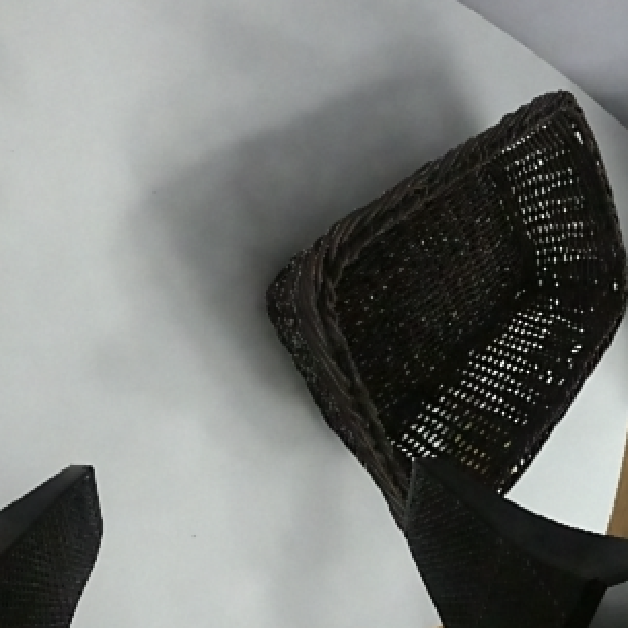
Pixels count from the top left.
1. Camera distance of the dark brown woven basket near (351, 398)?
0.217 meters
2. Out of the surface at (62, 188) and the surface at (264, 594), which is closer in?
the surface at (62, 188)
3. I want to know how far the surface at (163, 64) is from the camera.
0.272 meters
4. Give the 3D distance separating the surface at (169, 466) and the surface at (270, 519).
0.082 meters
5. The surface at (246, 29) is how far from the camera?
0.300 meters
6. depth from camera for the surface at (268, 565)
0.316 meters
